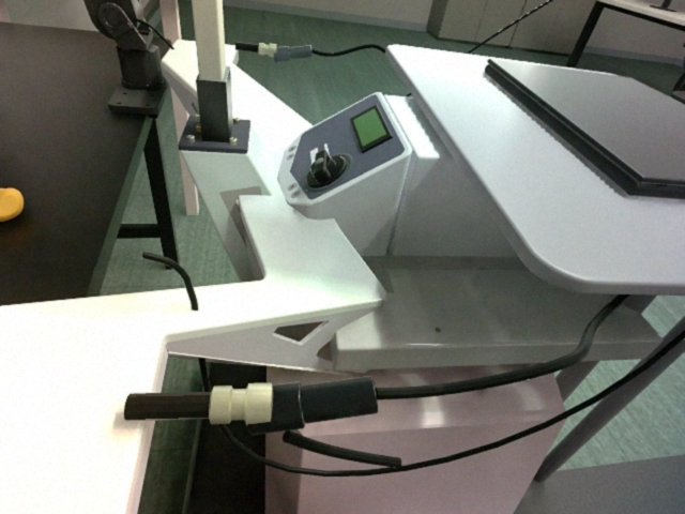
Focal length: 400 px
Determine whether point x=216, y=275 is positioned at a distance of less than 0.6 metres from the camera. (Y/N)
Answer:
N
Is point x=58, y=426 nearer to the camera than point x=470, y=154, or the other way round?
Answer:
point x=58, y=426
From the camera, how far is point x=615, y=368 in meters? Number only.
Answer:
1.224
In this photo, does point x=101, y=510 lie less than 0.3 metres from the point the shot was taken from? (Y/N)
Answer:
Y
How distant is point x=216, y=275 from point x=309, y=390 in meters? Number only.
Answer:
1.156
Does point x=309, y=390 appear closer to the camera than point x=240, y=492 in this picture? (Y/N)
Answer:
Y
